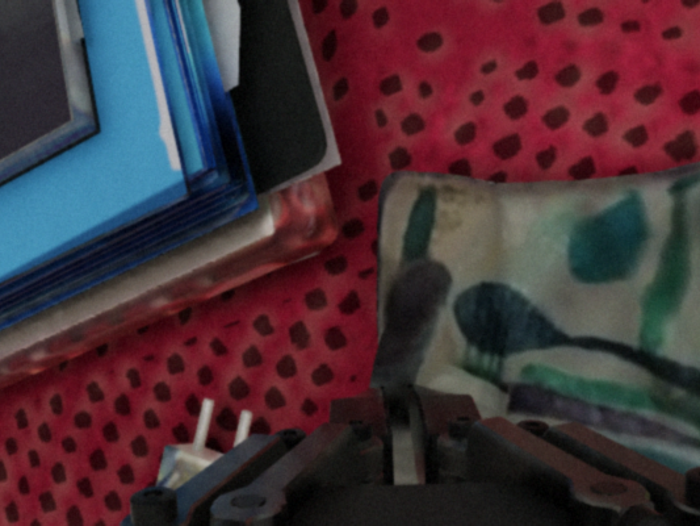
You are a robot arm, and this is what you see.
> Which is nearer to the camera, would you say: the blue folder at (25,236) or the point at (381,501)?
the point at (381,501)
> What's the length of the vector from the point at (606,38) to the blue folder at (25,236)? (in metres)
0.192 metres
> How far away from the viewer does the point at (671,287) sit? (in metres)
0.242 metres
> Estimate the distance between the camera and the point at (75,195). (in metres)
0.256 metres
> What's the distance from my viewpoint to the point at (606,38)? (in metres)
0.269 metres
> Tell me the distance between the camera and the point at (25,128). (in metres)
0.251 metres
